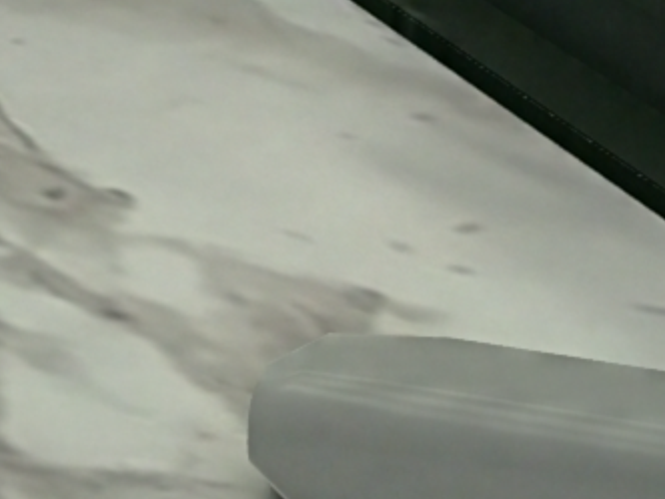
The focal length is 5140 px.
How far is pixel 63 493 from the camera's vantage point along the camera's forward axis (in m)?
0.67

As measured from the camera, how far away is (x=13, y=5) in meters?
0.82

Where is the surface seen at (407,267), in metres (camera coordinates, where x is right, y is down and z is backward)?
(0.011, 0.003, -0.740)

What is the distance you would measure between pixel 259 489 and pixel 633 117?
145 millimetres

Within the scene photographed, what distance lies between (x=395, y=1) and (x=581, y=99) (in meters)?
0.04

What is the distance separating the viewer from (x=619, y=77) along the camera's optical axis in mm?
810

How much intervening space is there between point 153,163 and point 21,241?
35 millimetres

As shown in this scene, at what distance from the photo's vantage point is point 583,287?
0.74 metres

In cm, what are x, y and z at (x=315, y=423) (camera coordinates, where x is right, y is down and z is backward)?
(-0.2, 2.2, -65.9)

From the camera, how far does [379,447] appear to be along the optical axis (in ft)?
2.15

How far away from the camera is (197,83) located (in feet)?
2.61

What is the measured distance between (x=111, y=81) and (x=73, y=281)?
7.1cm

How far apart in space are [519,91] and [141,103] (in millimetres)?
62

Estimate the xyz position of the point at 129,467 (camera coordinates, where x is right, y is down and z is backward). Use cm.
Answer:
(-2.7, 2.9, -67.9)

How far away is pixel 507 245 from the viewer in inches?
29.51

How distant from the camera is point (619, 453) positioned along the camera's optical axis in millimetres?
649

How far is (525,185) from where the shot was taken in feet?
2.52
